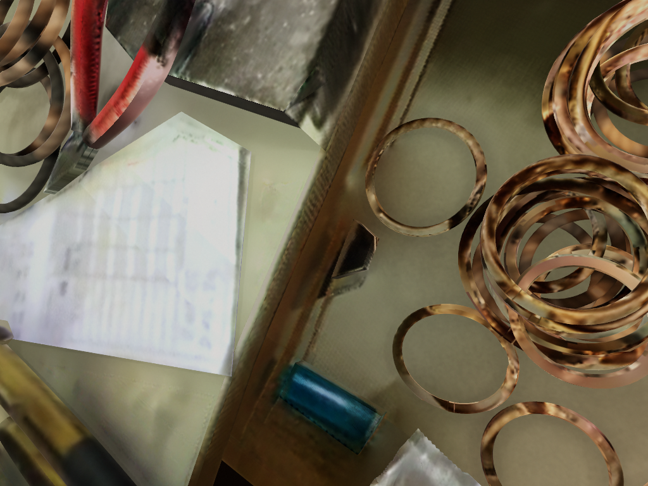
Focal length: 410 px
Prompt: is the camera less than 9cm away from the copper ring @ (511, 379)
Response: Nope.

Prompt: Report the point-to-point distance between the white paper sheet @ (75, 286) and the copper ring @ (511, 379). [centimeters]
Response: Approximately 19.4cm.

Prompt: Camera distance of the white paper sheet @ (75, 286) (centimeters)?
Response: Approximately 17.7cm.

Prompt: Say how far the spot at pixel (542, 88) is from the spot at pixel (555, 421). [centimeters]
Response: Approximately 15.4cm.

